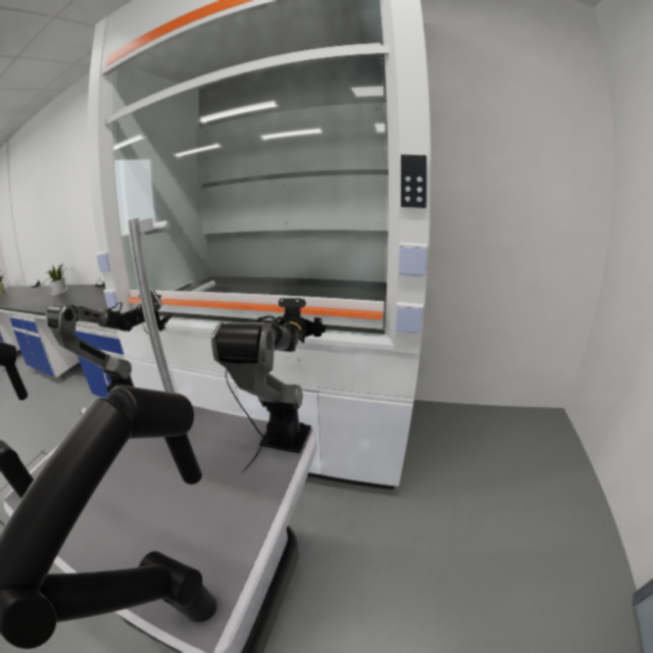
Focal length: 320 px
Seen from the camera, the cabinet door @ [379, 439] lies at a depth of 1.26m.
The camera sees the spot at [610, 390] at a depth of 1.31m.
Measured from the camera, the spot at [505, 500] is 1.28m away.
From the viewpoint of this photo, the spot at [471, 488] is 1.40m away.
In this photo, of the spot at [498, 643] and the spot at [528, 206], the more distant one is the spot at [528, 206].
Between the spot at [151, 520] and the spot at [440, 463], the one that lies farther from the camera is the spot at [440, 463].
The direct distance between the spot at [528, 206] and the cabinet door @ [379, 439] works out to 1.49m.
